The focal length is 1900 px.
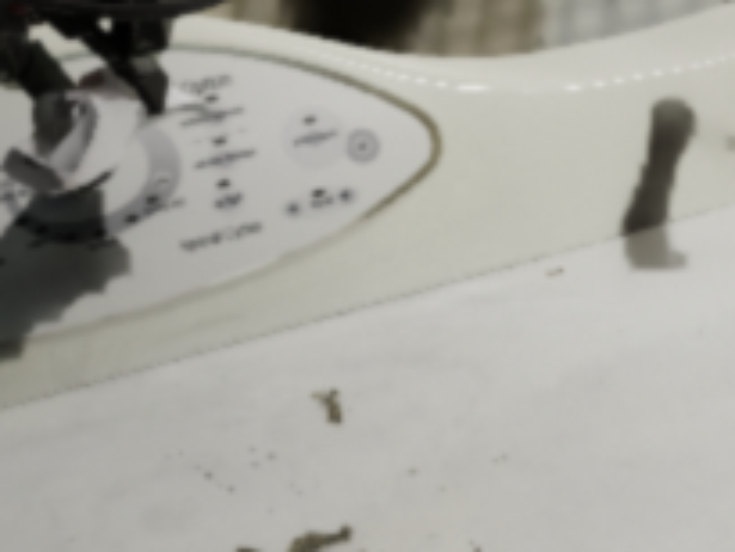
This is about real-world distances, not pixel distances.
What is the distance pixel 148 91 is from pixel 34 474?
0.587 ft

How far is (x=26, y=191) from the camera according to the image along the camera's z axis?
93.6 cm

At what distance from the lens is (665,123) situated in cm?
99.8

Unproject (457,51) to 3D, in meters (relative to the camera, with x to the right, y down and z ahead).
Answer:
(0.062, -0.156, 1.317)

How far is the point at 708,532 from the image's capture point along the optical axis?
0.68m

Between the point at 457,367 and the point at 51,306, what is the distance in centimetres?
20.9

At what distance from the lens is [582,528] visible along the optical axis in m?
0.70

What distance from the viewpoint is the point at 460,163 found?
976 millimetres

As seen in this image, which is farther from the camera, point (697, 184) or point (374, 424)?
point (697, 184)

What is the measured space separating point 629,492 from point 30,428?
0.31 m

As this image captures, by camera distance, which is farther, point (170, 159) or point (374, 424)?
point (170, 159)

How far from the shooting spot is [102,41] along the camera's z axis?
0.77 m

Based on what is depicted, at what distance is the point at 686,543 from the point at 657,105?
0.37m

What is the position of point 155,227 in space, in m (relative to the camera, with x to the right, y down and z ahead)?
(-0.106, -0.024, 0.944)

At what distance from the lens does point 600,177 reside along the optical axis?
990 millimetres

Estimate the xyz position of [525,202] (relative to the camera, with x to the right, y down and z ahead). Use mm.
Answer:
(81, -38, 981)

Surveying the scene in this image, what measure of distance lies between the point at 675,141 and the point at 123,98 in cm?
33.9

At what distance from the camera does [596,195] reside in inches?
38.91

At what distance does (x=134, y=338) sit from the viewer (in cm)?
93.9

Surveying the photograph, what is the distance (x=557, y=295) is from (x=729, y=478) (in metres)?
0.22
